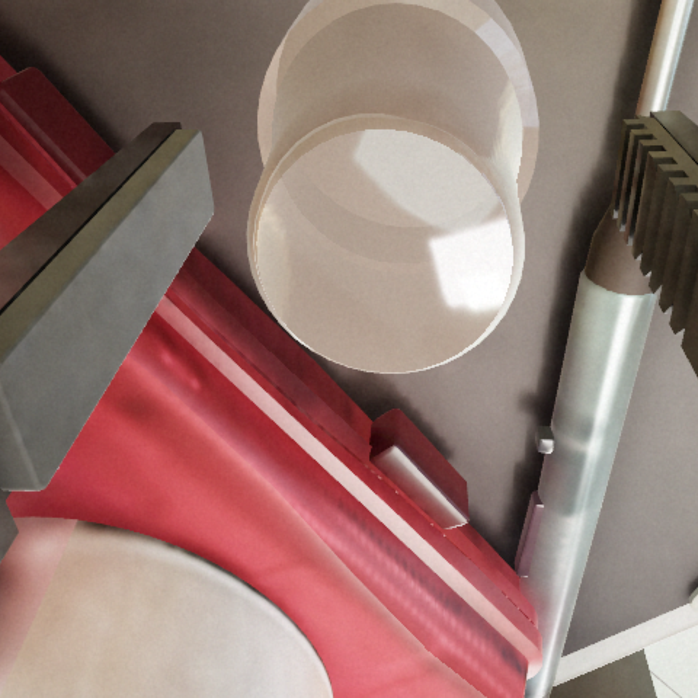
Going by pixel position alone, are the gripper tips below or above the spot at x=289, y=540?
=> The gripper tips appear above the spot at x=289, y=540 in the picture.
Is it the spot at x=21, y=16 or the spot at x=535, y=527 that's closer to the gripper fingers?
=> Considering the spot at x=21, y=16 and the spot at x=535, y=527, the one nearest the gripper tips turns out to be the spot at x=21, y=16.
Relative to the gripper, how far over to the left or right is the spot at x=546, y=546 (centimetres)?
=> Laterally, the spot at x=546, y=546 lies away from the gripper tips by 3 cm right.
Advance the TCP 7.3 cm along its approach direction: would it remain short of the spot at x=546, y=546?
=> Nope
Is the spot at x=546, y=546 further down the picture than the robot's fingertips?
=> Yep.
